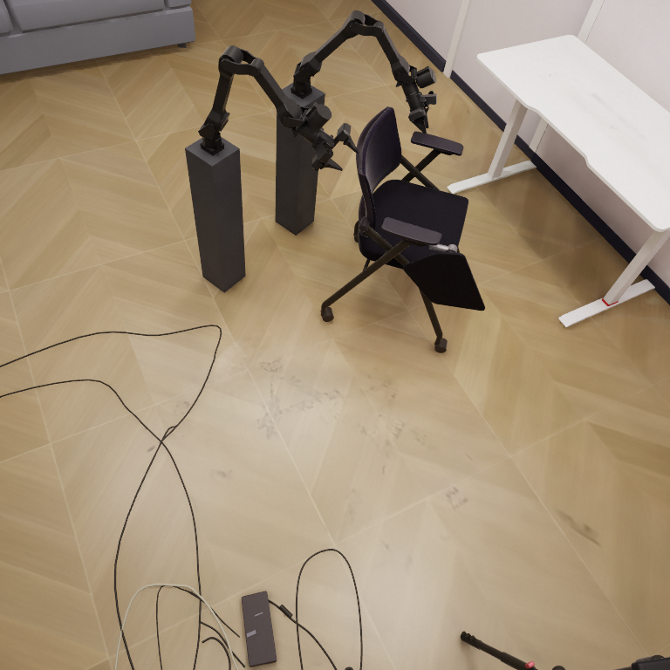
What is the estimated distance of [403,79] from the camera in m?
2.268

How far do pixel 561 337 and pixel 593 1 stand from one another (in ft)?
5.163

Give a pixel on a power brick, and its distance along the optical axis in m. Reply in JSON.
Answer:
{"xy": [253, 621], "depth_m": 1.940}

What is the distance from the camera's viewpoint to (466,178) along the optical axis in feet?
10.950

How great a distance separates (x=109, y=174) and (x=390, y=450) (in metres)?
2.040

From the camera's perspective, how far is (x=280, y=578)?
2.047m

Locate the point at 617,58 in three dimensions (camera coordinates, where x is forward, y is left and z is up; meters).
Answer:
(2.756, -1.314, 1.290)

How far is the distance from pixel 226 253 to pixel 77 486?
1.087 meters

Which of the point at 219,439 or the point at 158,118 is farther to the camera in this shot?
the point at 158,118

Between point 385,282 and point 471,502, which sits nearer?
point 471,502

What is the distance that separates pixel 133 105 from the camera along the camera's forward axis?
3429 mm

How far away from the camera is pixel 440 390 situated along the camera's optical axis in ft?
8.320

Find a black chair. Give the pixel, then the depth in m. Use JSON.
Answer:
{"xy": [401, 235], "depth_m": 2.083}

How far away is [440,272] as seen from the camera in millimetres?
2144

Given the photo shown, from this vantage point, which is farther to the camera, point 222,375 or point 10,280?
point 10,280

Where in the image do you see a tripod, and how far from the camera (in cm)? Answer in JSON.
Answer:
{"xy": [503, 659], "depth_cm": 173.0}

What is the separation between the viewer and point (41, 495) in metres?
2.132

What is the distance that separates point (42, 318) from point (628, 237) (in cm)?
284.0

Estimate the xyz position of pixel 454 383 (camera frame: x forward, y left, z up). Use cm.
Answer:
(256.2, -51.5, -21.0)

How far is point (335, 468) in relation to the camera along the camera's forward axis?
229.2 centimetres
